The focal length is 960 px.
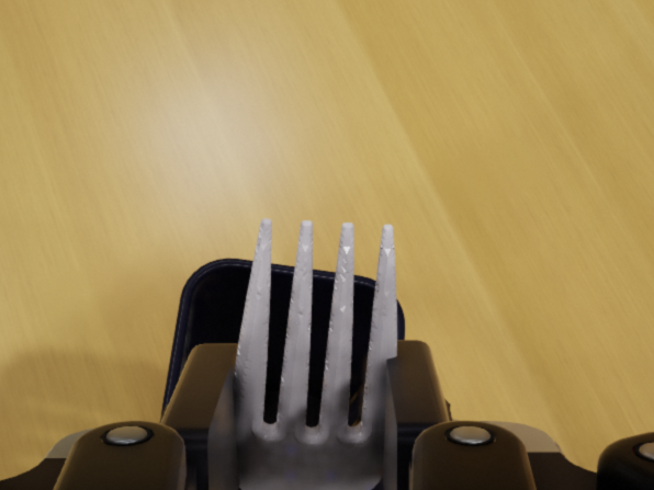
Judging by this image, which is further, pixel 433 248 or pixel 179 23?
pixel 179 23

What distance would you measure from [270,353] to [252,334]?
0.184m

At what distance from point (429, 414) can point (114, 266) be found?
0.283 m

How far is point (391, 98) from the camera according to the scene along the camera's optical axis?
43.5cm

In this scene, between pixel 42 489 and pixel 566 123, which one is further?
pixel 566 123

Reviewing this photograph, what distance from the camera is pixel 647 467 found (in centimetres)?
9.1

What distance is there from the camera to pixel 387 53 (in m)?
0.446

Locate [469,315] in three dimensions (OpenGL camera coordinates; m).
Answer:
(0.058, -0.029, -0.392)

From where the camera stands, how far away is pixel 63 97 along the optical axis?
0.409 m

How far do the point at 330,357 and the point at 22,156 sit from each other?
295 millimetres

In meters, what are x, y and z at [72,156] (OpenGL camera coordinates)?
(-0.105, 0.037, -0.397)

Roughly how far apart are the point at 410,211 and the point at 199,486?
12.14 inches

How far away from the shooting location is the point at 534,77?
45.4 cm

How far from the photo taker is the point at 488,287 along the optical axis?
399 millimetres

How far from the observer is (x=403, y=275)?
1.297 feet

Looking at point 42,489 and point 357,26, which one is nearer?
point 42,489

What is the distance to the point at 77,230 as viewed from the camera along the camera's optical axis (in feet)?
1.253

